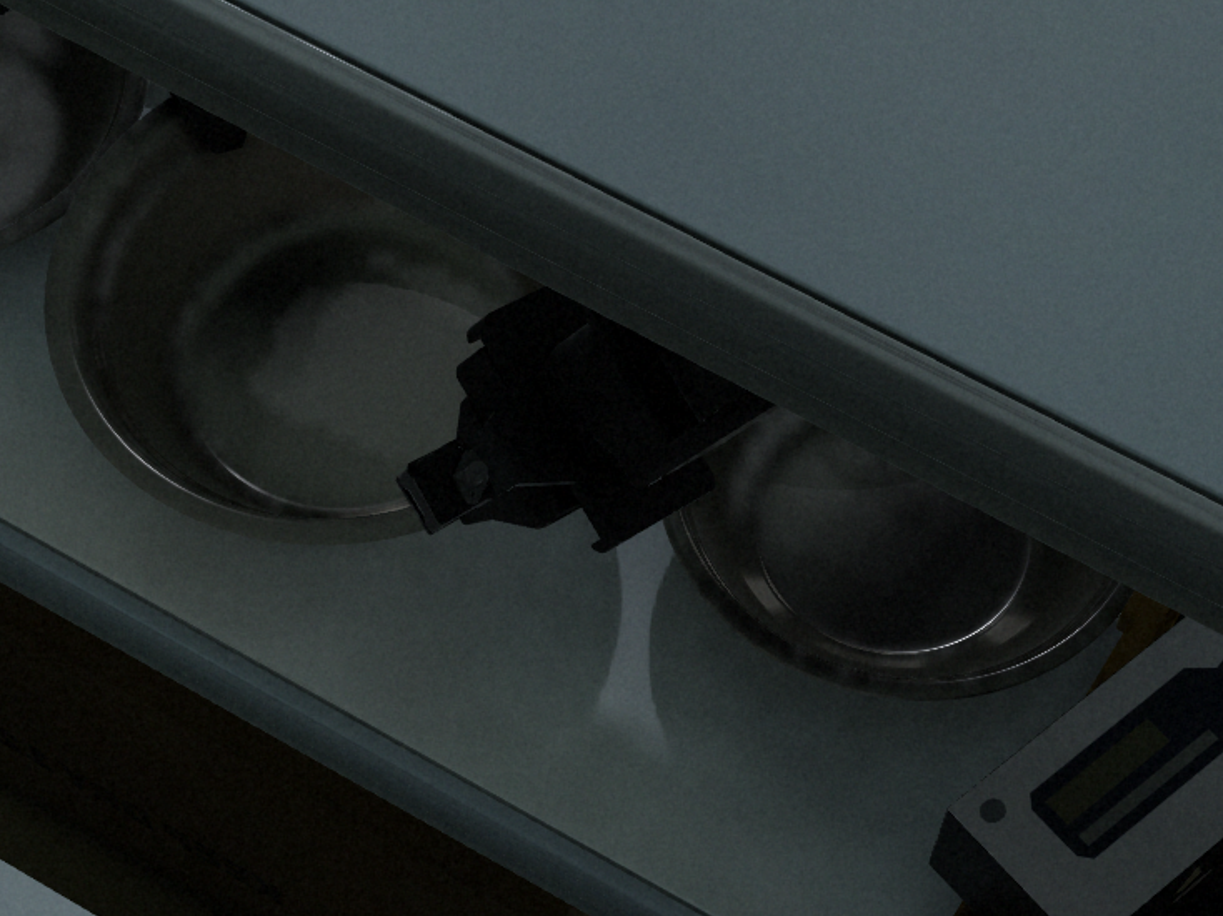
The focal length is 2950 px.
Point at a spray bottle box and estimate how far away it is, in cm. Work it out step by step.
Location: (1080, 831)
Edges: (1081, 699), (1222, 867)
Size in the image = sqrt((1222 - 1081)**2 + (867 - 699)**2) = 219 px
True size ~ 8.8 cm
Depth = focal length * true size / size in the image = 2950 * 8.8 / 219 = 118.5 cm
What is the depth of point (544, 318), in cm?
115.0
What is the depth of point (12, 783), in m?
1.72
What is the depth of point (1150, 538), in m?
0.79
